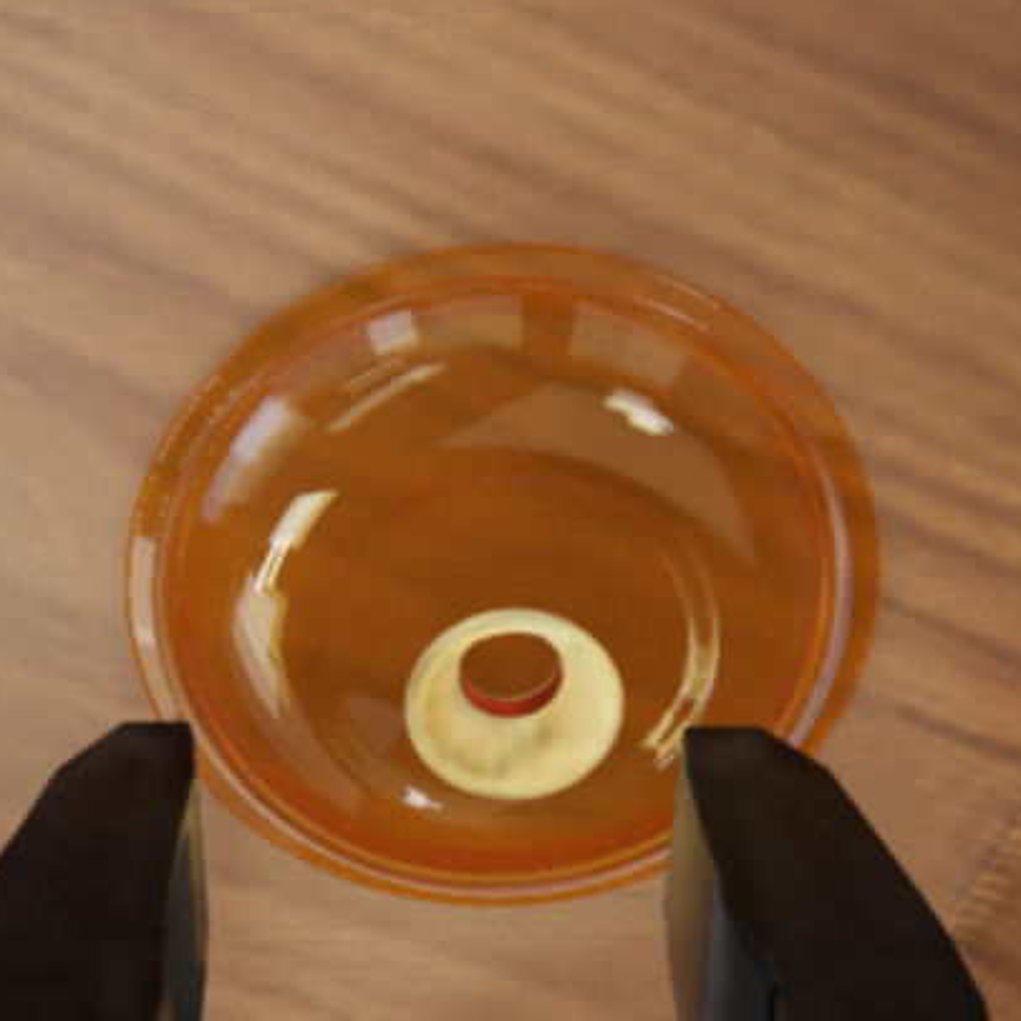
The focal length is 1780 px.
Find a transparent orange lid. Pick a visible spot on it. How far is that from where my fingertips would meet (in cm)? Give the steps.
Where the fingertips would meet: at (445, 829), depth: about 16.1 cm
Transparent orange lid: at (394, 707), depth: about 20.4 cm
Forward = object depth - fingertip depth = 20.4 - 16.1 = 4.3 cm
Right of the fingertips: about -0.5 cm
Down from the fingertips: about -0.4 cm
Total distance = sqrt(forward^2 + right^2 + down^2) = sqrt(4.3^2 + (-0.5)^2 + (-0.4)^2) = 4.3 cm
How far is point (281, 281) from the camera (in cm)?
19.8
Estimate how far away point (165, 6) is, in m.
0.186
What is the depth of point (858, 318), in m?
0.201
